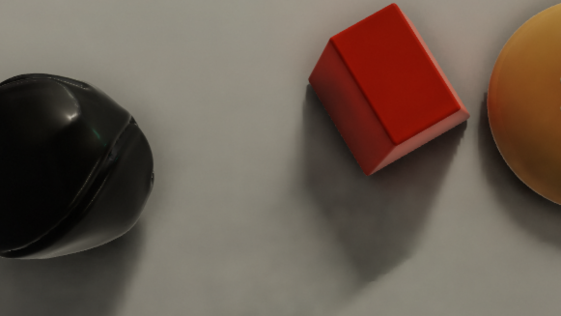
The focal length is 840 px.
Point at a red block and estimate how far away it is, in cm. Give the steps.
Position in the image: (378, 84)
Opposite edges: (346, 28), (418, 146)
Size in the image = √((418 - 346)² + (146 - 28)²) = 138 px
Actual size ≈ 4.5 cm
Distance from the camera = focal length × actual size / size in the image = 840 × 4.5 / 138 = 27.4 cm
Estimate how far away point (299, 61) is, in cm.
29.0
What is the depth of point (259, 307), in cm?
27.9
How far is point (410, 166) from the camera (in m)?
0.28
